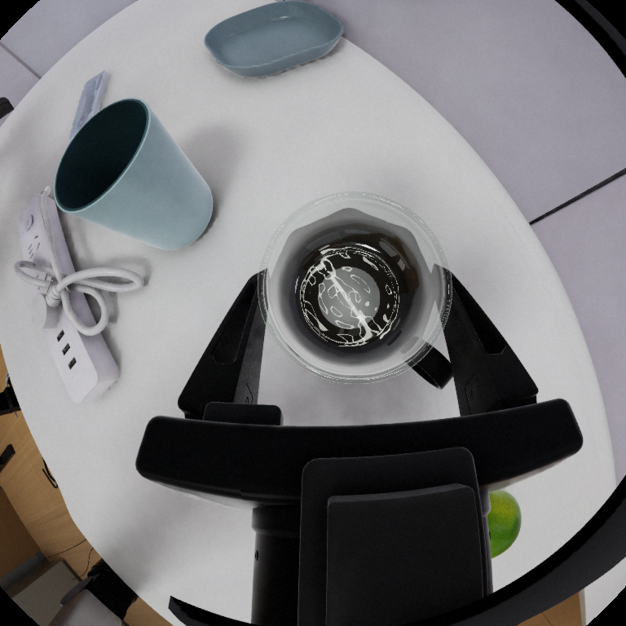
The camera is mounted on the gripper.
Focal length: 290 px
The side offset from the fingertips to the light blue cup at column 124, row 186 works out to 105 millimeters to the left.
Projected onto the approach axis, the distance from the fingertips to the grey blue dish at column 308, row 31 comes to 274 millimeters.
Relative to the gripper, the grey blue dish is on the left.
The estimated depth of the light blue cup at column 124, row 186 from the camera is 103 millimeters.
